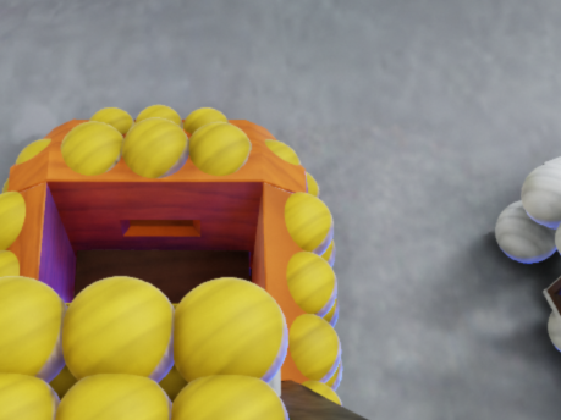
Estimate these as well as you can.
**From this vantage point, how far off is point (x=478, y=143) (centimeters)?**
22.5

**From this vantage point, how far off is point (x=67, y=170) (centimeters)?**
15.9

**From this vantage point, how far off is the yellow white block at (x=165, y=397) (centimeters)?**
9.4

